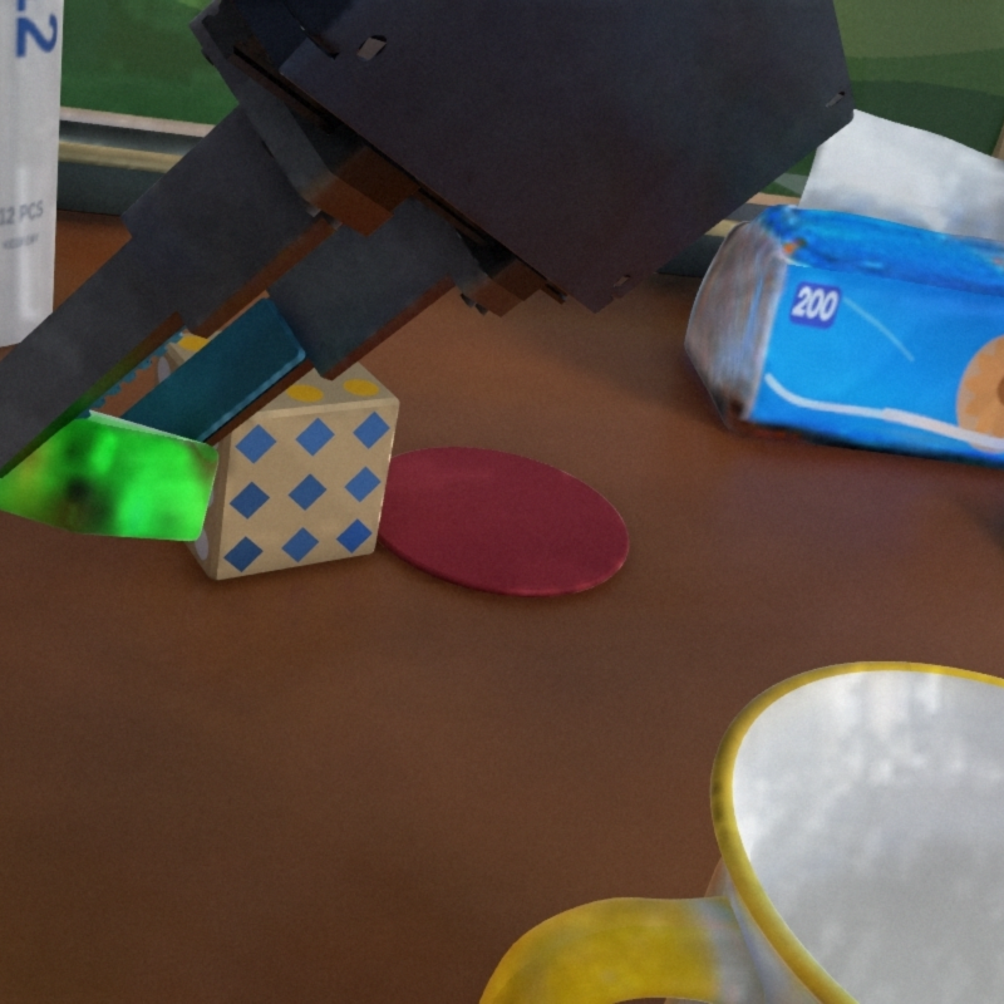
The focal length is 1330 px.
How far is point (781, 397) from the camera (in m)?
0.531
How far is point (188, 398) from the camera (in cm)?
28.7
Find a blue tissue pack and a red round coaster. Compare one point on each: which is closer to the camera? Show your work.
Blue tissue pack: pixel (983, 369), depth ≈ 53.9 cm
Red round coaster: pixel (528, 520), depth ≈ 44.4 cm
Comparison: 44.4 < 53.9
Answer: red round coaster
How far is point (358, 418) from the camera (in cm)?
38.1
